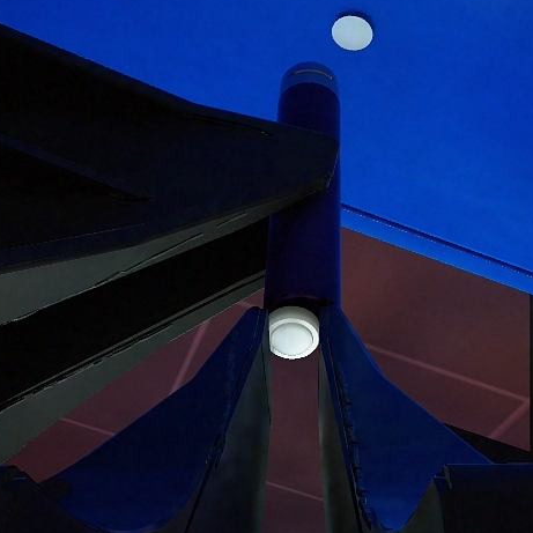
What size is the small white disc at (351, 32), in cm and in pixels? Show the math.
Physical span ~ 1.2 cm
Edge pixels: (331, 32), (372, 32)
Span in pixels = 372 - 331 = 41 px
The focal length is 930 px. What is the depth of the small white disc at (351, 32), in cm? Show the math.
Depth = focal length * physical span / span in pixels = 930 * 1.2 / 41 = 27.2 cm
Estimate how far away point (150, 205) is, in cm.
15.3
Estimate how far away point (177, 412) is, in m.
0.10
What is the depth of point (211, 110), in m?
0.17
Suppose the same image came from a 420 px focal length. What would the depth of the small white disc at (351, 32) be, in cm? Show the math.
Depth = focal length * physical span / span in pixels = 420 * 1.2 / 41 = 12.3 cm
